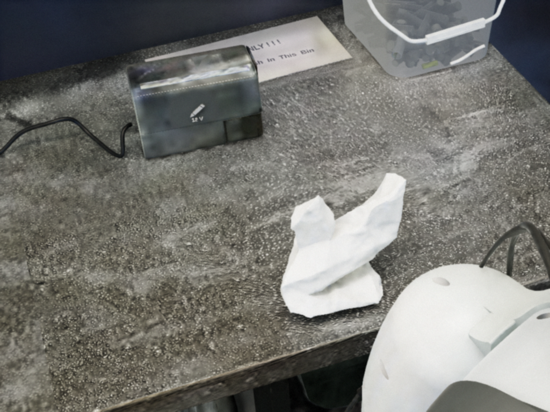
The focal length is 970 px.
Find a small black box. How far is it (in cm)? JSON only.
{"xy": [198, 109], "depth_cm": 120.3}
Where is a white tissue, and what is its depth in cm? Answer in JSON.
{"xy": [341, 268], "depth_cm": 99.8}
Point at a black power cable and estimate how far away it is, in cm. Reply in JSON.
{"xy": [125, 128], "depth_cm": 123.6}
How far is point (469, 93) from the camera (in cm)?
130.5
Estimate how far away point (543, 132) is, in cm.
123.2
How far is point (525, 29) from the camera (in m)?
1.65
